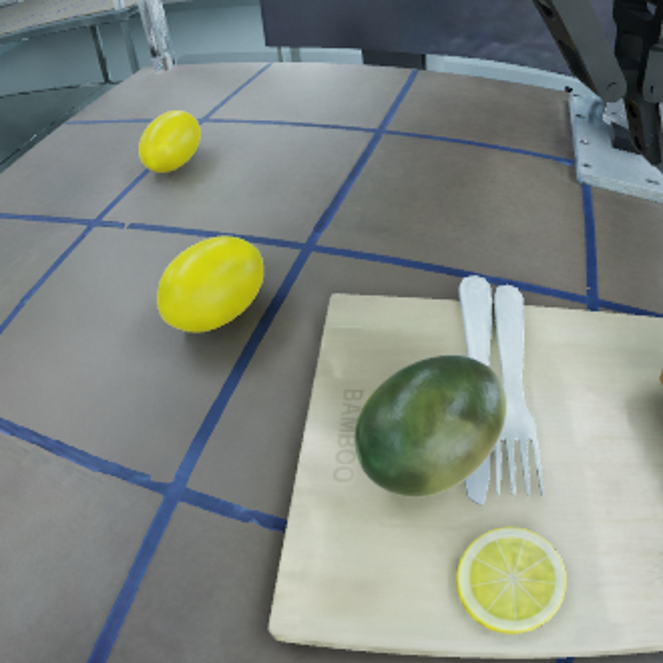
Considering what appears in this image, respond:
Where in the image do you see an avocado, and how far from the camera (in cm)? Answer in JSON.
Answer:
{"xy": [402, 426], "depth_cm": 24.2}

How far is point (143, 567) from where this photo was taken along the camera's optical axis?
27.4cm

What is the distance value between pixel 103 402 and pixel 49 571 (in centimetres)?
12.7

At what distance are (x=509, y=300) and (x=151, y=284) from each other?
289 millimetres

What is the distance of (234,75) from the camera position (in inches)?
31.38

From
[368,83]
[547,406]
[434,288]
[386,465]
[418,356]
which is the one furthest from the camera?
[368,83]

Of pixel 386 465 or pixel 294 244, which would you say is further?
pixel 294 244

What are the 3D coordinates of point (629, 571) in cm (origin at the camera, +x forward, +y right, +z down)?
(23.7, 15.9, 12.5)

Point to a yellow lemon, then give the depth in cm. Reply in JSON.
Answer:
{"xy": [179, 141], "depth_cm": 54.4}

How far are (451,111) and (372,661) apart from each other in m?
0.63

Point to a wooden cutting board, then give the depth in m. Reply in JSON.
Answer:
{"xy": [336, 559], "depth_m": 0.258}

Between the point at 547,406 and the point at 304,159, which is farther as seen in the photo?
the point at 304,159

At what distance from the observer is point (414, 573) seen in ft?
0.82

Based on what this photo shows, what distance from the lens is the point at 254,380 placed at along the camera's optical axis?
1.195ft

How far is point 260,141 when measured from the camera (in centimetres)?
61.3

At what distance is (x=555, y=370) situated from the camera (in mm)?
332

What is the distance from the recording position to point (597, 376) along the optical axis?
326mm

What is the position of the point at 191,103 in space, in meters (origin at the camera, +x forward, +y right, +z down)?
(0.726, -0.202, -0.334)

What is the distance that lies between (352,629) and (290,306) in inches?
9.67

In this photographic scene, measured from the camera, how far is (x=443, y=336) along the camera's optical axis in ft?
1.18
